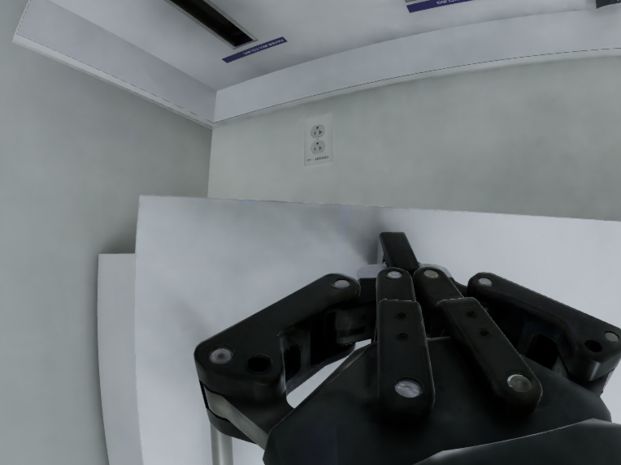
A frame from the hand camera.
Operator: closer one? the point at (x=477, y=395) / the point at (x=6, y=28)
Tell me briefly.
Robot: The point at (x=477, y=395), I think.
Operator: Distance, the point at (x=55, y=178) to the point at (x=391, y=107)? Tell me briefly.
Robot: Roughly 0.699 m in a straight line.
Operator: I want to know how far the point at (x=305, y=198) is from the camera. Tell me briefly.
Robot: It's 0.843 m away.
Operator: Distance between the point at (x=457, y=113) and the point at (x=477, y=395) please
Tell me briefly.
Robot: Somewhere around 0.721 m.
